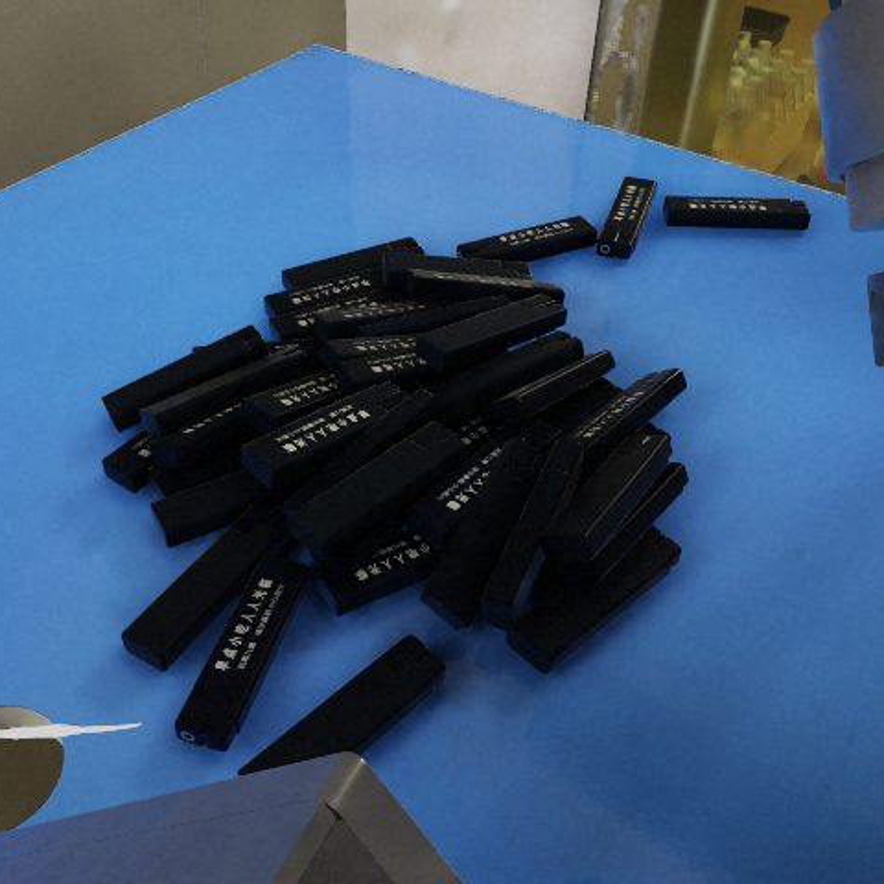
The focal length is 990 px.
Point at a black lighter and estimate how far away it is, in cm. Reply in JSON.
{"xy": [372, 686], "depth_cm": 33.5}
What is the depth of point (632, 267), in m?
0.544
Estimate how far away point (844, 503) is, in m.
0.408
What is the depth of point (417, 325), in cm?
47.3
